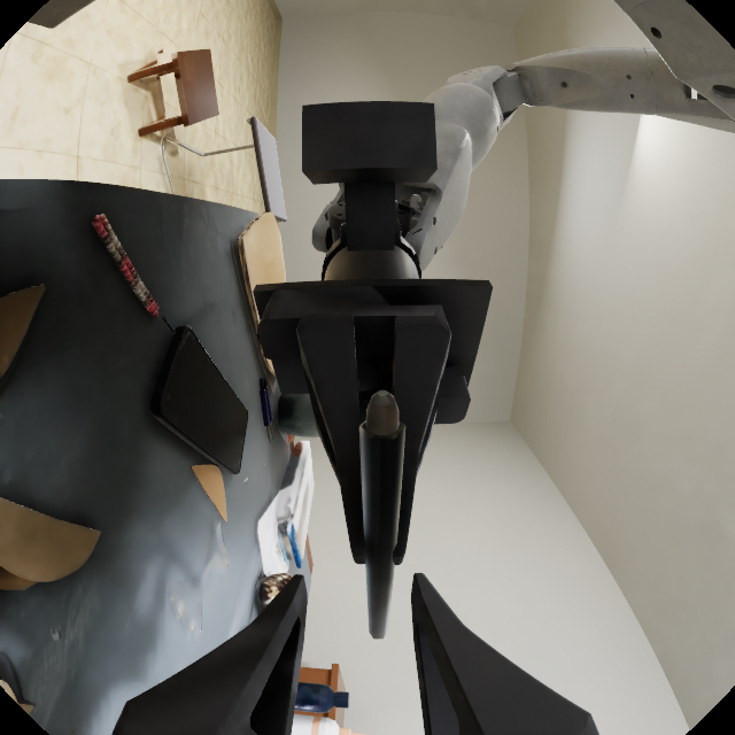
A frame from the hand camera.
> Taking depth into account, what's the distance between the black phone at column 213, row 426 and the dark pencil at column 386, row 472, in centimeters?
That's roughly 26.0cm.
> Any idea how far point column 72, row 453 is from point column 291, row 710, in centimeters?
That's roughly 15.5cm.
> Guess how far the dark pencil at column 386, row 472 is from the lens. Measure in centimeters.
I'd say 6.5cm.
> Work out how far the black phone at column 213, row 426 is from the camera's viewpoint. Measure in centimeters.
The black phone at column 213, row 426 sits about 27.9cm away.
